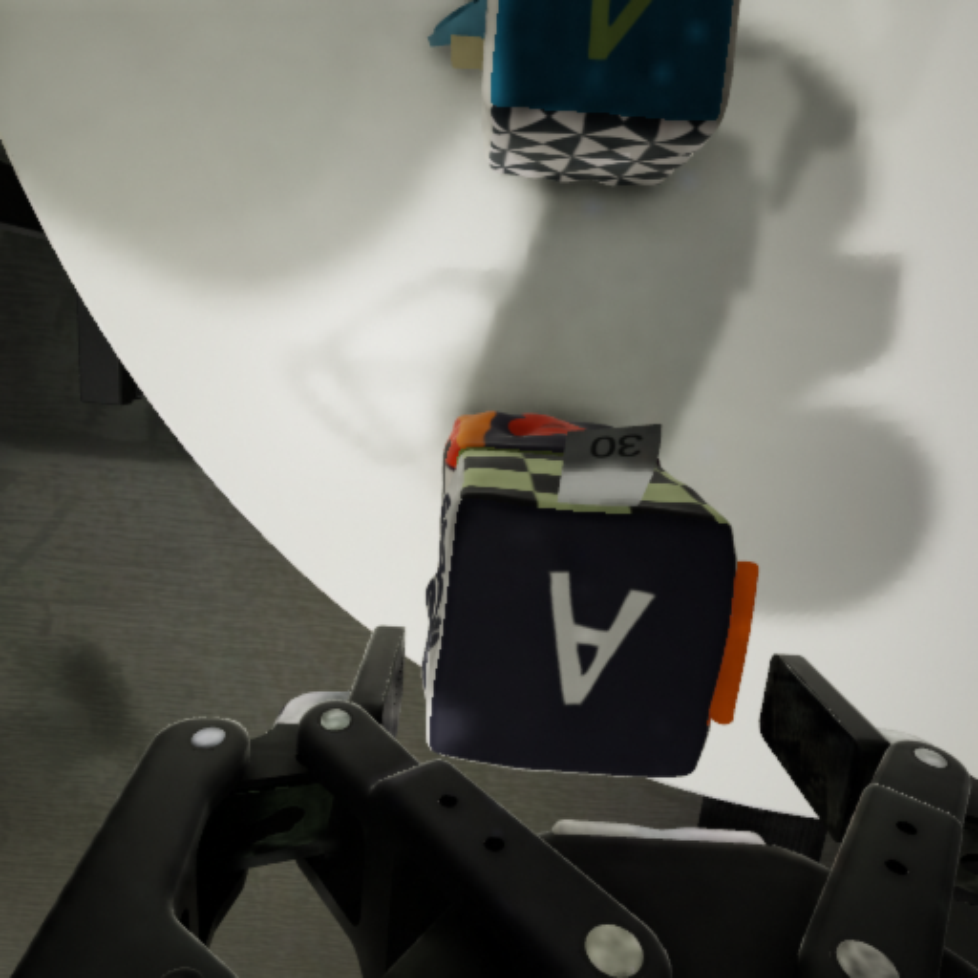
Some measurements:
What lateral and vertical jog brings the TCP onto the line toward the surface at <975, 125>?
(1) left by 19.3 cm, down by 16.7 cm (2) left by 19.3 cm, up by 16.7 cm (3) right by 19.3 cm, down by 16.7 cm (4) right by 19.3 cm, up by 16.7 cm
4
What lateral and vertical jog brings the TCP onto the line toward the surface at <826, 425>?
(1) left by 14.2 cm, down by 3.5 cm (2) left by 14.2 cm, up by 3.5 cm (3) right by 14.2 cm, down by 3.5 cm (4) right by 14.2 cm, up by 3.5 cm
4
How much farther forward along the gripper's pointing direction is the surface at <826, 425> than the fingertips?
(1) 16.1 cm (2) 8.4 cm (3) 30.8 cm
1
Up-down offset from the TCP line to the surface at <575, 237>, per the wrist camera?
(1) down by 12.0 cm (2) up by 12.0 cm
2
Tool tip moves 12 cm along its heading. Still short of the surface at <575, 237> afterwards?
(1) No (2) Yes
2
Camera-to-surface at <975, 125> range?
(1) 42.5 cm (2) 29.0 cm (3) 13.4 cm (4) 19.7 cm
2
